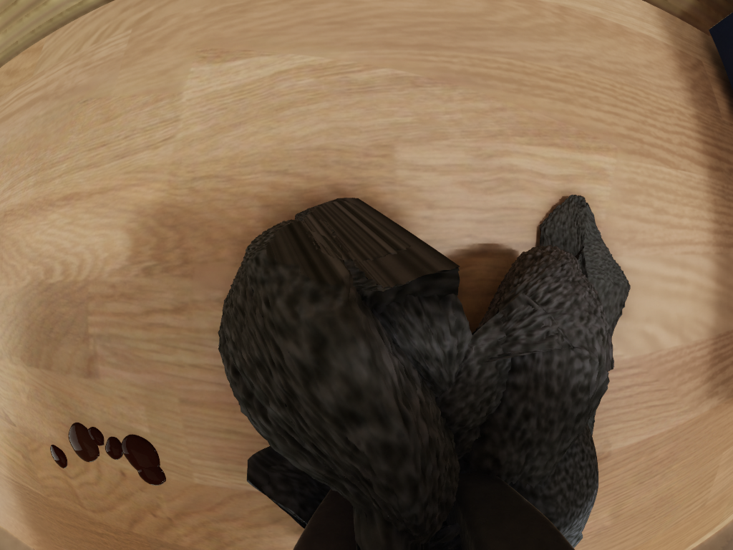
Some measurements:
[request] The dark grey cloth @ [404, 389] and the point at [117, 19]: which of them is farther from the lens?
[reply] the point at [117, 19]
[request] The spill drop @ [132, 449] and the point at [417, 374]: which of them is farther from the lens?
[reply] the spill drop @ [132, 449]
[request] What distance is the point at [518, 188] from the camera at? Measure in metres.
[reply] 0.13 metres
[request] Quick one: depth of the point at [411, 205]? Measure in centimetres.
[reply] 13 centimetres
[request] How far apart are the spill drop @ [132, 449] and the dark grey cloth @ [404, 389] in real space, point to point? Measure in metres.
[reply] 0.16 metres
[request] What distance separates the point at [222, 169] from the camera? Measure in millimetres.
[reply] 134 millimetres
